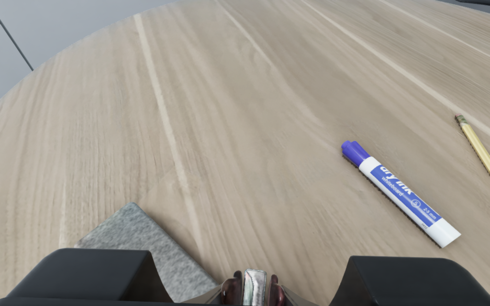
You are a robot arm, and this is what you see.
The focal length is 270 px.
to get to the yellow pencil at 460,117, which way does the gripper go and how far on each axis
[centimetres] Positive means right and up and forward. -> +24.0, +4.4, +20.9
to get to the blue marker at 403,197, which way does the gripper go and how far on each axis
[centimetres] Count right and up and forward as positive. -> +12.9, +0.3, +9.6
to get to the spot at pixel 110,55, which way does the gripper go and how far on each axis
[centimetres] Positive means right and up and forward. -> -23.3, +10.4, +33.4
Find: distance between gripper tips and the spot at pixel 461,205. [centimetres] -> 21.7
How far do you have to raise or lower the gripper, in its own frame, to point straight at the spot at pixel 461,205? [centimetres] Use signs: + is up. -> -1.0
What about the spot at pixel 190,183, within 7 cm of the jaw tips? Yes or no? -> no
